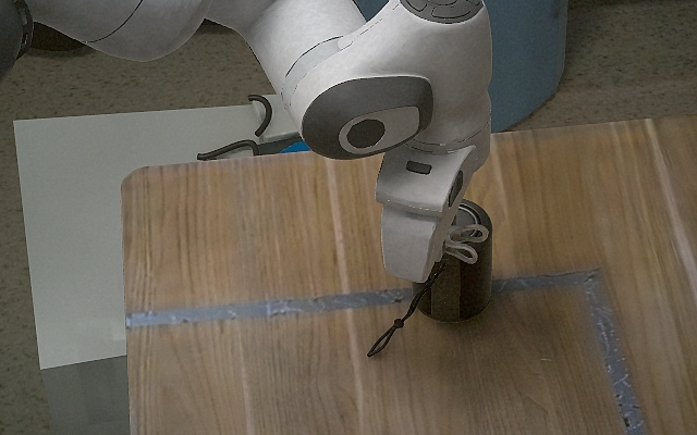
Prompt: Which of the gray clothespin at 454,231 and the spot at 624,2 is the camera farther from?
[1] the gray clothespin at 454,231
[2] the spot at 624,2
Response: [2] the spot at 624,2

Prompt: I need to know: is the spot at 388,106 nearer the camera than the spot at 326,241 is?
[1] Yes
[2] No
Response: [1] Yes

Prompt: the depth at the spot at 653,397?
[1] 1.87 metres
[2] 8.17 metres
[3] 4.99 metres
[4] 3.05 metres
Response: [1] 1.87 metres

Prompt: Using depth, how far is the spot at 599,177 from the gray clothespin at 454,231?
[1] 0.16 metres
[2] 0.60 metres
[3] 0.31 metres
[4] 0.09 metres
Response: [3] 0.31 metres

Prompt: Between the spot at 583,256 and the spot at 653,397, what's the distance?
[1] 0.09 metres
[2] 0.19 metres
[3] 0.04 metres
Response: [2] 0.19 metres

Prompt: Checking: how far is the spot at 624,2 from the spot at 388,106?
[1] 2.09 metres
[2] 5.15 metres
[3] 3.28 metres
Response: [1] 2.09 metres

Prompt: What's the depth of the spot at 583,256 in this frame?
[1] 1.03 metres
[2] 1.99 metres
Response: [2] 1.99 metres

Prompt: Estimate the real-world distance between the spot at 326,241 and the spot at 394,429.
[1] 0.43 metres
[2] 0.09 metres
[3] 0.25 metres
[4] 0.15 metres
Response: [3] 0.25 metres

